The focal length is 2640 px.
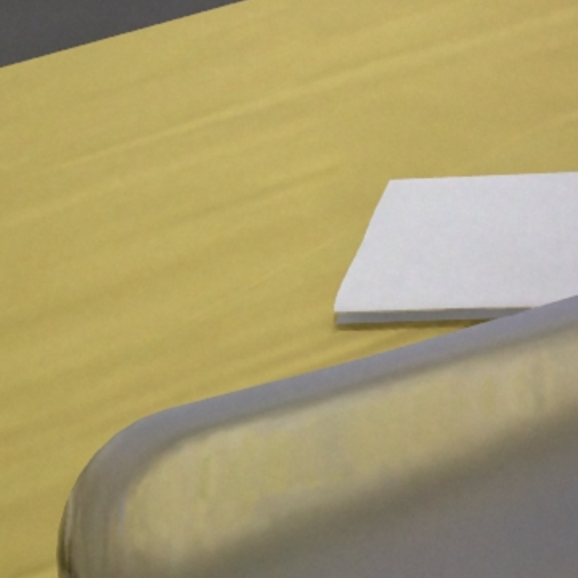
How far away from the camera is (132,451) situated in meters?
0.25

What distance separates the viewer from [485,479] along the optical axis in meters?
0.26

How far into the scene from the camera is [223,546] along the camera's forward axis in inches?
9.68

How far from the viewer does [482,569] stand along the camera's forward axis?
259mm

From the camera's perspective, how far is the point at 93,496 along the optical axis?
0.830 ft

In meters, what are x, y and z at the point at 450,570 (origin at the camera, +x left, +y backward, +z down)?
(-0.016, -0.257, 0.028)

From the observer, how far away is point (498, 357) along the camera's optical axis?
0.856 feet

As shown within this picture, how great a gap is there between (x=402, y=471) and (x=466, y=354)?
0.02 metres

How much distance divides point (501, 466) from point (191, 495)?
3.3cm

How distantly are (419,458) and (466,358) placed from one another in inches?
0.50

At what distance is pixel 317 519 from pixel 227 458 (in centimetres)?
1.1

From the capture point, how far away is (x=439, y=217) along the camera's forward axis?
0.47 meters

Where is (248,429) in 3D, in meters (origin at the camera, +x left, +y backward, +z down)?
(0.004, -0.250, 0.013)

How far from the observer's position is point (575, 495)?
0.26 metres

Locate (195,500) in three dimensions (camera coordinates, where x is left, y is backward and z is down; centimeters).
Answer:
(0.9, -24.5, 2.0)

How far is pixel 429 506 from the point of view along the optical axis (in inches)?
10.05
